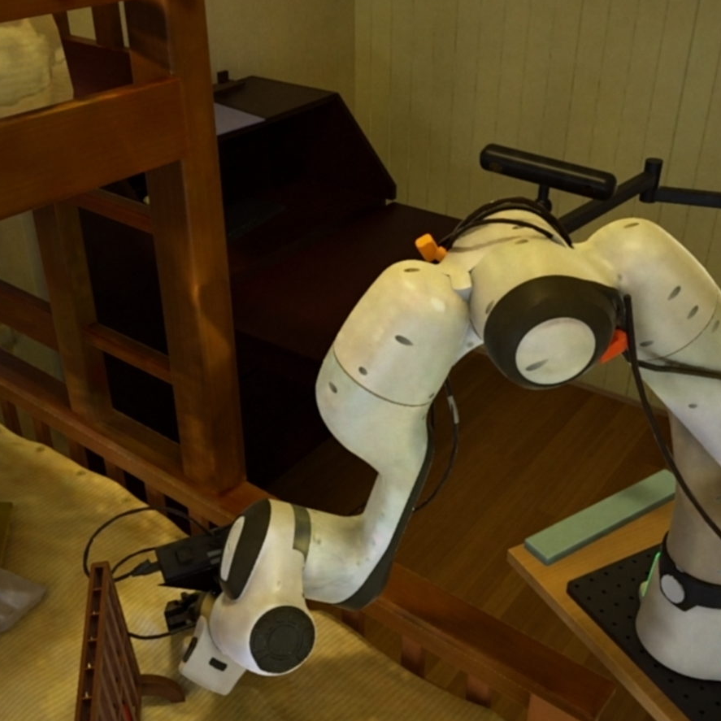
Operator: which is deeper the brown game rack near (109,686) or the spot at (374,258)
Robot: The spot at (374,258).
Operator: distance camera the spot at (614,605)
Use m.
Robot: ~1.2 metres.
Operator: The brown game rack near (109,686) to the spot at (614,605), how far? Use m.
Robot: ~0.6 metres.
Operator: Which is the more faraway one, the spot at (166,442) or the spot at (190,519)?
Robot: The spot at (166,442).
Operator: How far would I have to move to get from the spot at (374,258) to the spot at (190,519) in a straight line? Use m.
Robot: ~1.3 metres.
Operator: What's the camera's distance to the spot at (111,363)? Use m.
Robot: ~2.4 metres.
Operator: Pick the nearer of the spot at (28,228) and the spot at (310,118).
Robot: The spot at (28,228).
